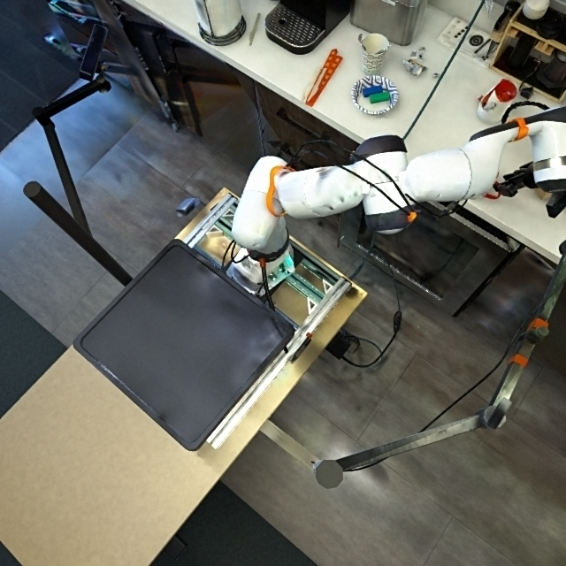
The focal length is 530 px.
distance camera the surface at 300,327
159 centimeters
How far from the camera would you say the drip tray at 293,26 is?
181 centimeters
the camera and the surface at 446,51 more than 300 centimeters apart?
nope
Which lies at a shorter distance from the camera: the surface at 272,131 or the surface at 485,120?
the surface at 485,120
Is the surface at 488,167 further away from the camera than the surface at 364,357?
nope
